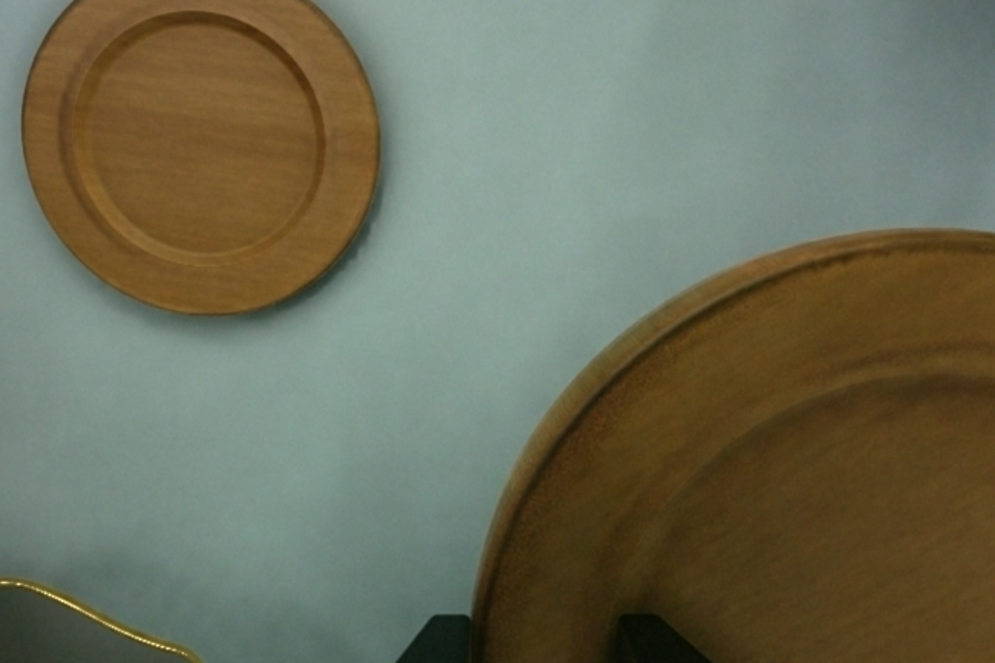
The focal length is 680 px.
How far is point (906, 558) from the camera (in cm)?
7.1
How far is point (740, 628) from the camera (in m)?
0.072
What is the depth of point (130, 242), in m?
0.176
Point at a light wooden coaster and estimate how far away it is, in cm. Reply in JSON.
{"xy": [147, 78], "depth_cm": 17.2}
